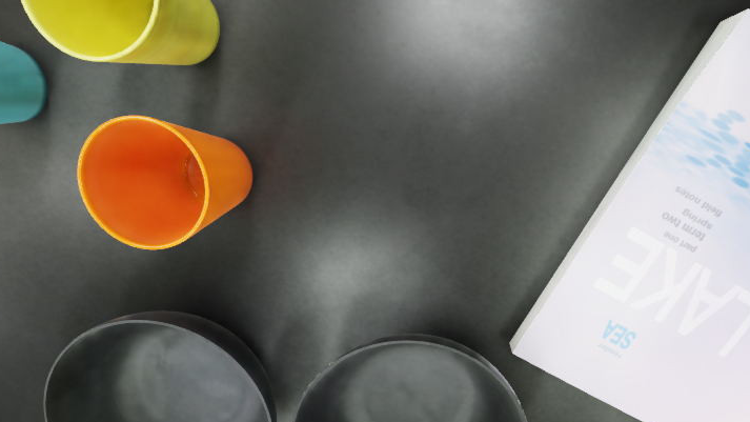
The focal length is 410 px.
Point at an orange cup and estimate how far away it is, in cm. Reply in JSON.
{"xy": [165, 207], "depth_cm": 29.0}
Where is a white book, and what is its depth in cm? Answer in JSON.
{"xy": [710, 357], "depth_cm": 31.5}
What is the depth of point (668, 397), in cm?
32.4
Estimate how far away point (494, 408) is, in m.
0.336
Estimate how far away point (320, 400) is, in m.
0.317
